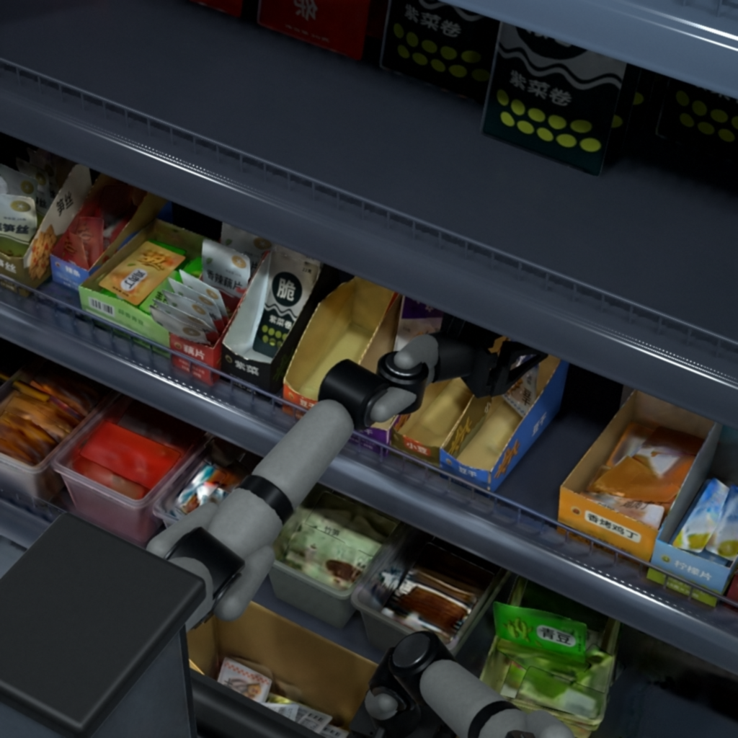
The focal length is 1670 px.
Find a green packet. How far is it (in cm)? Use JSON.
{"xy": [546, 633], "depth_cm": 217.5}
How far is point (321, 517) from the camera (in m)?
2.343
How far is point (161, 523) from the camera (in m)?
2.416
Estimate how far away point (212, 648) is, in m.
2.145
